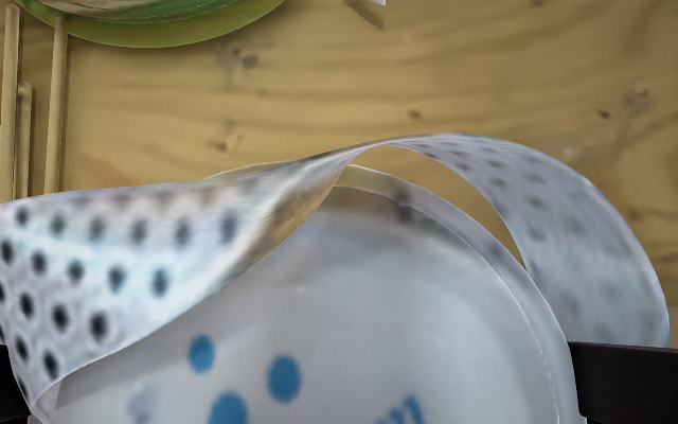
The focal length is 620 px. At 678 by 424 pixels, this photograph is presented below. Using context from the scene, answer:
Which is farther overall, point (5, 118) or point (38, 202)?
point (5, 118)

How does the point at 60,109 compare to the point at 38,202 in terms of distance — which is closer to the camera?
the point at 38,202

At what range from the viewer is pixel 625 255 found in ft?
0.294

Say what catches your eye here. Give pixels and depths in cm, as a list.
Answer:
- skewer (52,186): 14.0 cm

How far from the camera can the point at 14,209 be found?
0.081 m

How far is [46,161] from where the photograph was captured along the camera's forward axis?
14.2 cm

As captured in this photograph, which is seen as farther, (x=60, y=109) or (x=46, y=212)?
(x=60, y=109)

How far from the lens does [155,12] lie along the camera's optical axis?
5.58 inches

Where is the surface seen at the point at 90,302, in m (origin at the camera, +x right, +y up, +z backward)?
(-0.029, -0.011, -0.073)

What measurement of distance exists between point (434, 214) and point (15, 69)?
0.374 ft

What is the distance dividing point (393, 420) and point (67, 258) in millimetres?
48

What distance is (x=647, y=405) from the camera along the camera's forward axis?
69 mm

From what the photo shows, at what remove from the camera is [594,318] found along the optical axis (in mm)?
94

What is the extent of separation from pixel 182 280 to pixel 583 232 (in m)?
0.060

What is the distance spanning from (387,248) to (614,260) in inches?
1.32

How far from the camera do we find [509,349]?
8.7 cm

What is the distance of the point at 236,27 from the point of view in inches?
6.05

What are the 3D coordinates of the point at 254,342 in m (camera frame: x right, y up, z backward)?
(-0.012, -0.019, -0.088)
